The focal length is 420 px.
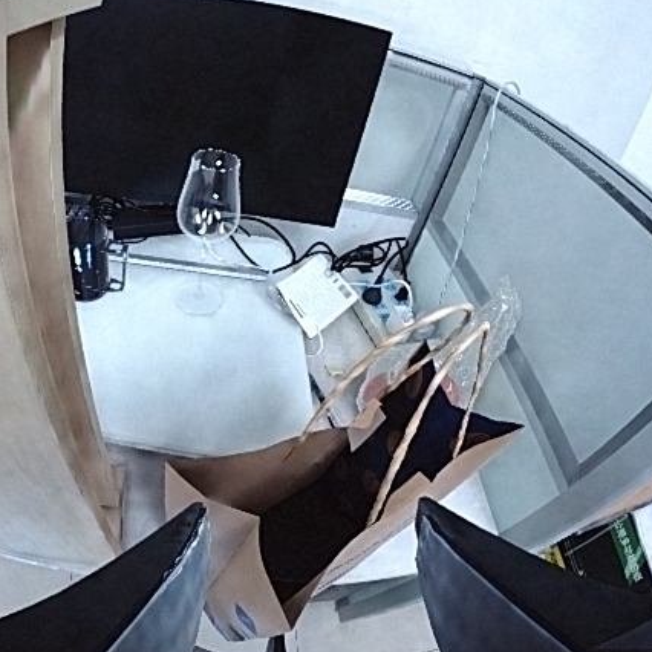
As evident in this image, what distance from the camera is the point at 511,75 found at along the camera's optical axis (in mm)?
648

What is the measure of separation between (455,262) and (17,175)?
2.100ft

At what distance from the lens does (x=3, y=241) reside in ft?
0.33

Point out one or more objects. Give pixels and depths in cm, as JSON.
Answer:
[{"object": "brown paper bag", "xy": [369, 479], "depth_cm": 40.5}, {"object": "cup", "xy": [92, 265], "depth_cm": 49.0}, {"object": "wine glass", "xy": [219, 187], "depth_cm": 44.8}]

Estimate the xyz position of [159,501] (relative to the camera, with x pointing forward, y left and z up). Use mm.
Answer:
(438, 187, -209)

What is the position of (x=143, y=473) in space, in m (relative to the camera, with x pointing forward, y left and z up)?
(0.454, 0.213, -0.182)

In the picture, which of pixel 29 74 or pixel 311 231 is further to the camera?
pixel 311 231

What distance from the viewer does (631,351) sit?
376 millimetres

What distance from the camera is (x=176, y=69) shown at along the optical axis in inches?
18.07

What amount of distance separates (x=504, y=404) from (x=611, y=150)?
711 mm

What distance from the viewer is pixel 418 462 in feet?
1.09

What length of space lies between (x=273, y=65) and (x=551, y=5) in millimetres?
558

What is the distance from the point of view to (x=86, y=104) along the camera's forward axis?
467 mm

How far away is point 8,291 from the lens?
11.1 cm

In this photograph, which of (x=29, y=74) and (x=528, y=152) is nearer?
(x=29, y=74)

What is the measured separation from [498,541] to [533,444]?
503 mm

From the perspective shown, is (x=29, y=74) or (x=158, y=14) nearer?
(x=29, y=74)

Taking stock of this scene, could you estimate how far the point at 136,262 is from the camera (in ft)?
1.99
